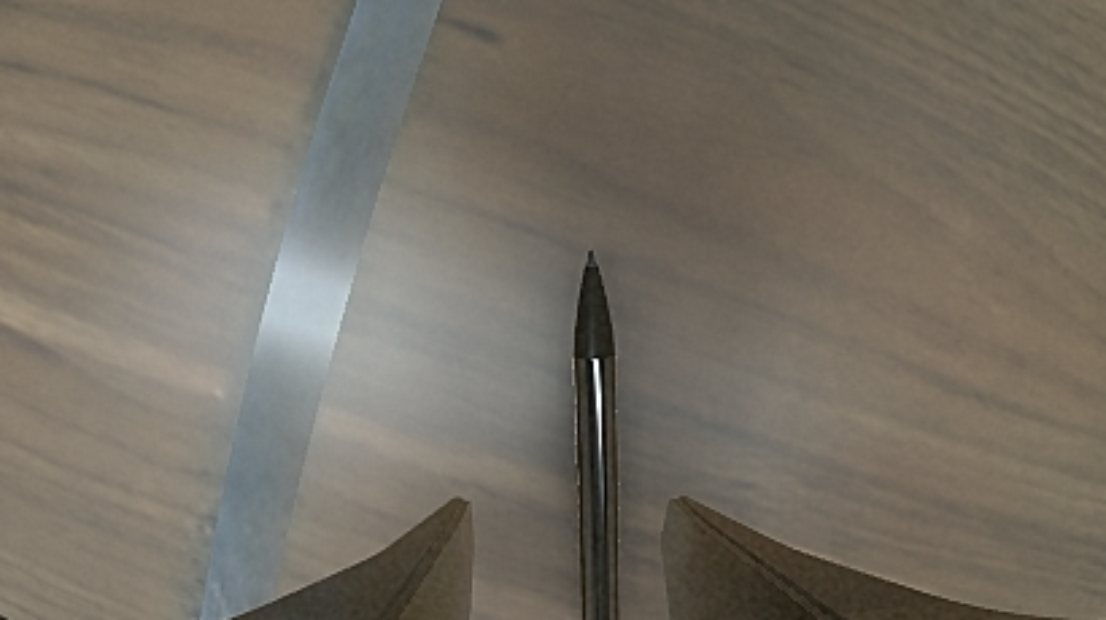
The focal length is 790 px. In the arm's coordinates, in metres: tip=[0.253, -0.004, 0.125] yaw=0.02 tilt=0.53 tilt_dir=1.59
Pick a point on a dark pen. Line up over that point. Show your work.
Dark pen: pixel (600, 508)
Going straight down, the gripper lands at: (559, 444)
Gap right in the picture ≈ 0.008 m
Gap up in the picture ≈ -0.010 m
Picture right, in the arm's axes = (cos(yaw), sin(yaw)) = (cos(0.02), sin(0.02)) = (1.000, 0.020)
Picture up, in the arm's axes = (-sin(yaw), cos(yaw)) = (-0.020, 1.000)
Move = gap right * picture right + gap up * picture up = 0.008 * (1.000, 0.020) + (-0.010) * (-0.020, 1.000) = (0.008, -0.010) m
Target = tip + move = (0.253, -0.004) + (0.008, -0.010) = (0.261, -0.014) m
Distance to move = sqrt(0.008^2 + (-0.010)^2) = 0.013 m
Lined up before the move (within 0.02 m)? 0.013 < 0.02, so yes
